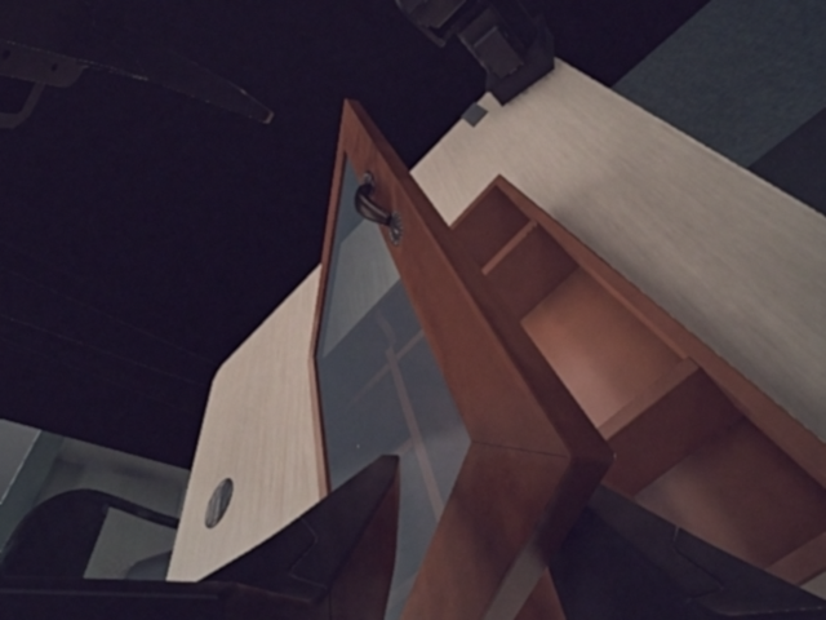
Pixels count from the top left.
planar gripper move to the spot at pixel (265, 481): 15.9 cm left; 18.0 cm down
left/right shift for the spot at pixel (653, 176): 12.8 cm right
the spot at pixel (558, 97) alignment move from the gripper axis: 10.2 cm right; 16.2 cm up
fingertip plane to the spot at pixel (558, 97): 34.5 cm
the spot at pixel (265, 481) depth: 44.6 cm
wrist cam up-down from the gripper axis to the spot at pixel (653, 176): 8.3 cm up
